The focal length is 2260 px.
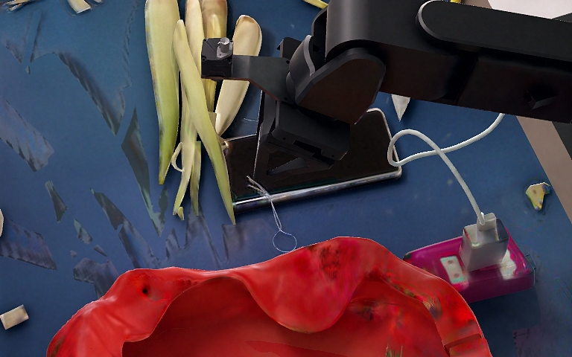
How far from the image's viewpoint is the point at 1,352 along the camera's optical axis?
201.6cm

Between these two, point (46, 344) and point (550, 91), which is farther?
point (46, 344)

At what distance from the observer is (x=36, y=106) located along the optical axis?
85.50 inches

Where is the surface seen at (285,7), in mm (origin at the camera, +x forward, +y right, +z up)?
(2235, 0, 169)

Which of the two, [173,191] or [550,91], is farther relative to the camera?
[173,191]

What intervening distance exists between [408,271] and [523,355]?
0.447ft

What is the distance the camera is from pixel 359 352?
2004 mm

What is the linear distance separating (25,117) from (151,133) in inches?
4.84

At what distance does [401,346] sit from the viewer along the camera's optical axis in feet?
6.430

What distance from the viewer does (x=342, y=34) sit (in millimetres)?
1785

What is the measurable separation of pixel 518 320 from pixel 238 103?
34.7 centimetres

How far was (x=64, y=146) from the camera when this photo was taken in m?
2.144

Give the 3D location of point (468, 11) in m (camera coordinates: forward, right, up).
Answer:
(1.807, 0.146, 0.133)

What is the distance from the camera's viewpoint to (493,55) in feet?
5.898

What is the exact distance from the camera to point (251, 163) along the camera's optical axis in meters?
2.113

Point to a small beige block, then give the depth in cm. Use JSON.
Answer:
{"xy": [8, 317], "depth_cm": 202.8}

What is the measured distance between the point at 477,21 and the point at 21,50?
58.0 cm

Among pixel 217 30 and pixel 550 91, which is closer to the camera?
pixel 550 91

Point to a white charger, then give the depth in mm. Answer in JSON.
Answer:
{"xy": [485, 240], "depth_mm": 1970}
